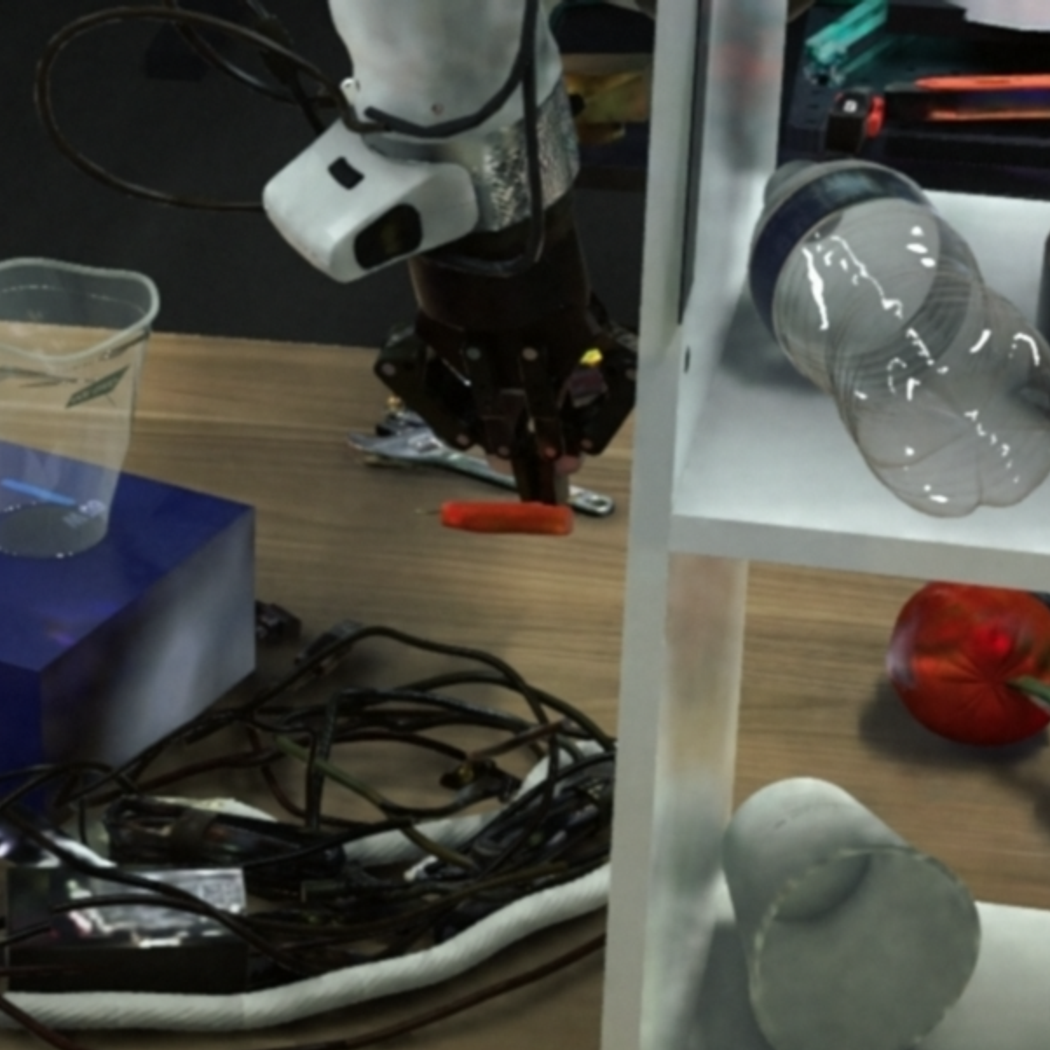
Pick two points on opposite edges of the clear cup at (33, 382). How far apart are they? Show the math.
Physical size ≈ 13.0 cm
Edges: (8, 552), (52, 259)
Size in the image = sqrt((52 - 8)^2 + (552 - 259)^2) = 296 px
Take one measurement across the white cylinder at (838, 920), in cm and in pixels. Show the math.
Physical size ≈ 8.7 cm
Edges: (741, 941), (970, 893)
Size in the image = sqrt((970 - 741)^2 + (941 - 893)^2) = 234 px
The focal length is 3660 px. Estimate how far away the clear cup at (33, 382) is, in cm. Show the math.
Depth = focal length * physical size / size in the image = 3660 * 13.0 / 296 = 160.7 cm
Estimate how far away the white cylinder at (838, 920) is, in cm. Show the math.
Depth = focal length * physical size / size in the image = 3660 * 8.7 / 234 = 136.1 cm
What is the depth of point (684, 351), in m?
1.083
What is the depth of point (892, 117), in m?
2.007
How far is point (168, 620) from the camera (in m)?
1.586
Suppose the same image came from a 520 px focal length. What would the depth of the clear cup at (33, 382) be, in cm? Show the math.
Depth = focal length * physical size / size in the image = 520 * 13.0 / 296 = 22.8 cm
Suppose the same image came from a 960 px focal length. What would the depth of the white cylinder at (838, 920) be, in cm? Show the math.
Depth = focal length * physical size / size in the image = 960 * 8.7 / 234 = 35.7 cm
